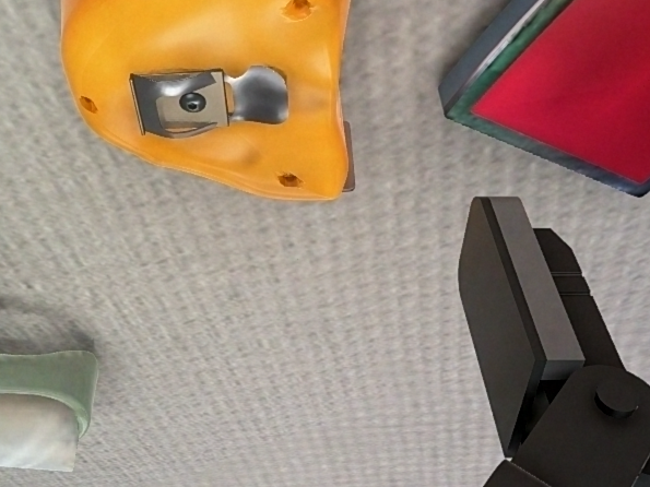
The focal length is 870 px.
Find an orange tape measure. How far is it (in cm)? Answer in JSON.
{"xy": [237, 69], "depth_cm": 18.5}
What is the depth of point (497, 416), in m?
0.131
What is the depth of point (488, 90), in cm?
22.7
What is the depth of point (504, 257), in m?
0.130
